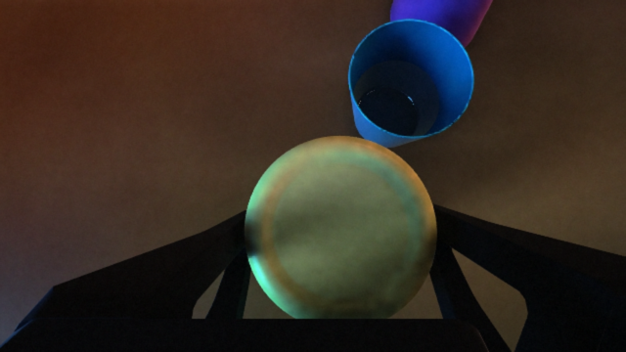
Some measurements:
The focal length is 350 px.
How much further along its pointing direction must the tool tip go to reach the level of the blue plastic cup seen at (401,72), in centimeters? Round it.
approximately 16cm

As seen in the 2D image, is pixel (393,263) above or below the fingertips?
below

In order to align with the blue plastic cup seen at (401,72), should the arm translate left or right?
right

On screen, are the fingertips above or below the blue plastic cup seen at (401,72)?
below

